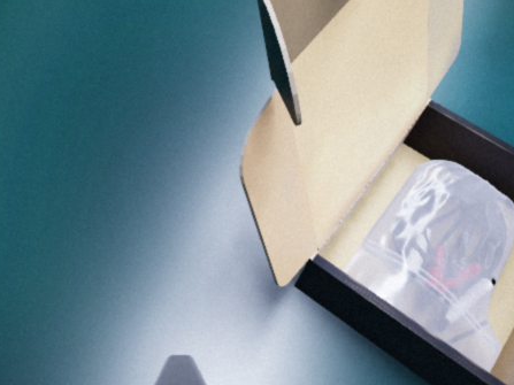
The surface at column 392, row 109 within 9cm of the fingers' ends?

No

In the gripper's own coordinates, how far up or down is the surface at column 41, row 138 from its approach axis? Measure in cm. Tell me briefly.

It's 3.0cm down.

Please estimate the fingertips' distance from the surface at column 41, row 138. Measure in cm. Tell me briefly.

Around 21.8cm, I'd say.

